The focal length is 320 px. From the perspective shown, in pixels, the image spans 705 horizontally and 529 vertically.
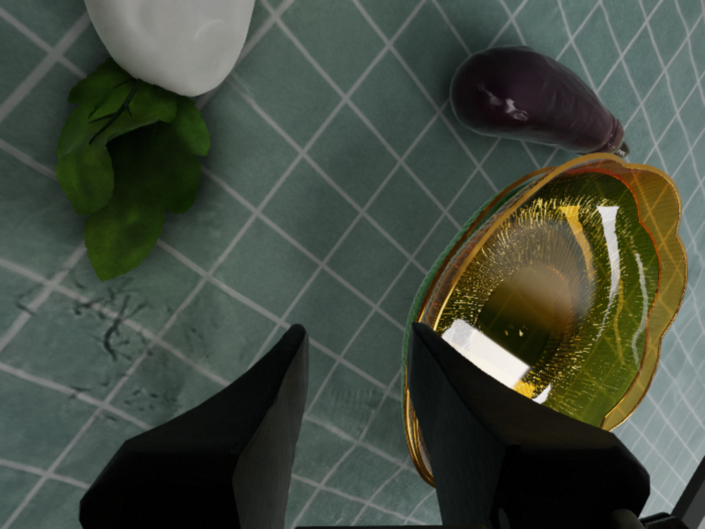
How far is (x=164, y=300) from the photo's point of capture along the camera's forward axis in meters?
0.152

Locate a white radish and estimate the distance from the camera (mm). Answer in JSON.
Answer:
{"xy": [139, 157], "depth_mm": 124}

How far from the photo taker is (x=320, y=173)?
0.172 m

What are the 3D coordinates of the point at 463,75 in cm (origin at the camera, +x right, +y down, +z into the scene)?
(5.7, -9.7, 16.2)

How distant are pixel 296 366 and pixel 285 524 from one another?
7.07 inches

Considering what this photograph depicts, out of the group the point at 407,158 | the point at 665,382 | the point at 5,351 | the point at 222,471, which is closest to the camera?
the point at 222,471

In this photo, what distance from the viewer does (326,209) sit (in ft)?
0.582

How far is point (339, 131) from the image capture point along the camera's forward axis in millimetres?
171

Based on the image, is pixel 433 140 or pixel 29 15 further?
pixel 433 140

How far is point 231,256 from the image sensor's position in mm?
156

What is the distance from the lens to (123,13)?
0.321ft

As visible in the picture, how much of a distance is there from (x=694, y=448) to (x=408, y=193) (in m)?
0.634

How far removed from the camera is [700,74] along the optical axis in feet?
0.973

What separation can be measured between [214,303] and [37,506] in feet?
0.410

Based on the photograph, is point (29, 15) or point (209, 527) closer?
point (209, 527)

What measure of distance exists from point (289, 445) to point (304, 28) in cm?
18.0

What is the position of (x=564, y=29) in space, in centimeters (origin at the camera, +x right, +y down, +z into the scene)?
(14.8, -16.4, 22.0)

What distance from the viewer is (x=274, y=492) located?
7.1 centimetres
